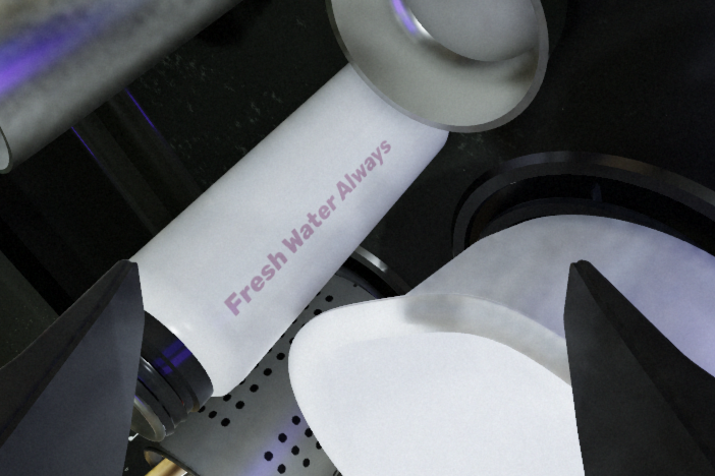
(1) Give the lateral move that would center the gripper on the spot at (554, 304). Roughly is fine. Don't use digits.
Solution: Right: eight centimetres
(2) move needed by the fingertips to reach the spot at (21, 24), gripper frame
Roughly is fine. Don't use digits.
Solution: Left: twelve centimetres, up: two centimetres and forward: fifteen centimetres
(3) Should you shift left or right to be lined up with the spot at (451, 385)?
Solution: Right
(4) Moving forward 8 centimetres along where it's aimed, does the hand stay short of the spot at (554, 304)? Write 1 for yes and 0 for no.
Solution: 1
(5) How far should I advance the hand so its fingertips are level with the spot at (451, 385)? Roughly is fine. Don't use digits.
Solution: Twenty-six centimetres
